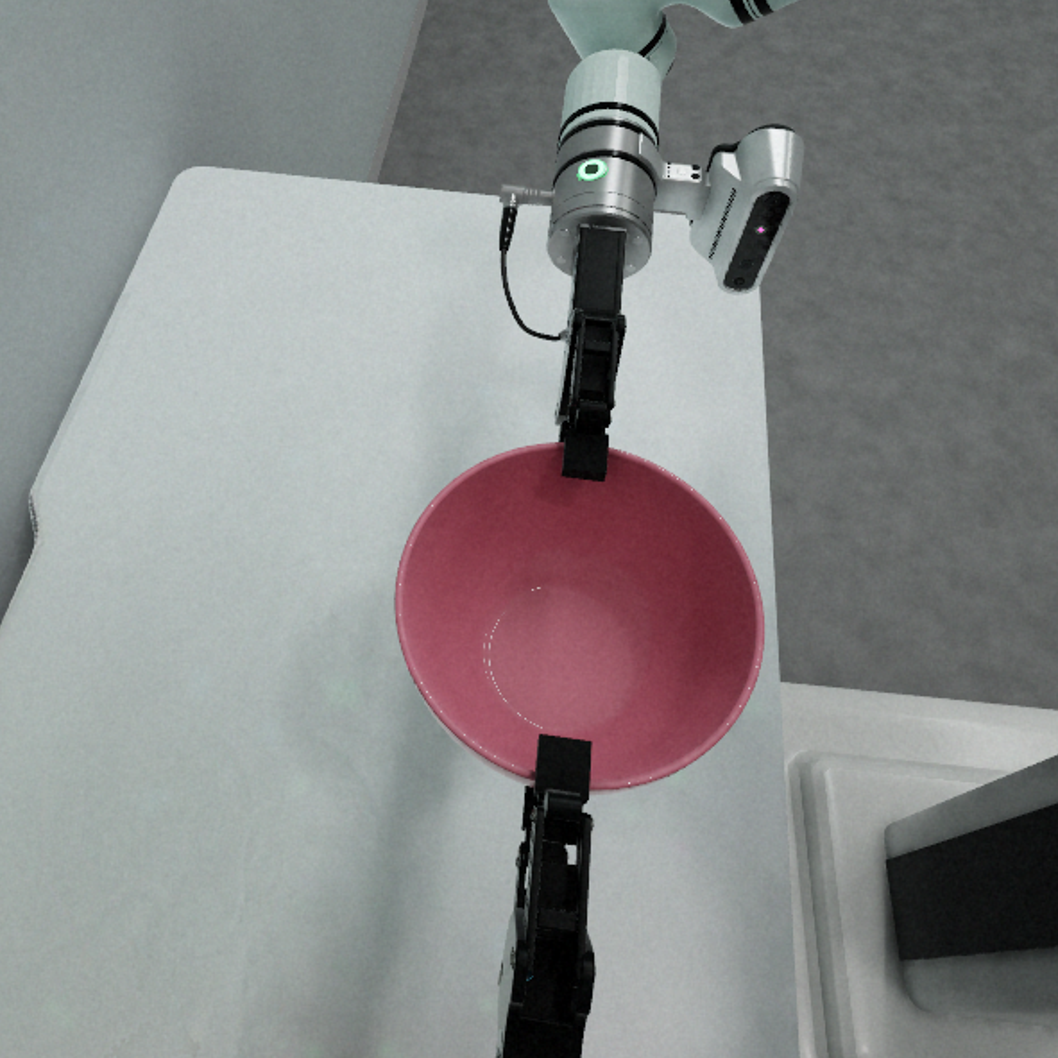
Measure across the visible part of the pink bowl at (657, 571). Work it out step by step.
Real size ~ 14.5 cm
Opposite edges: (394, 598), (764, 638)
Size in the image = sqrt((764 - 394)**2 + (638 - 598)**2) = 372 px
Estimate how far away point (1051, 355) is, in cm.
174.3
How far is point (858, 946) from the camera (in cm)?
89.0
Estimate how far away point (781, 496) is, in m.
1.575
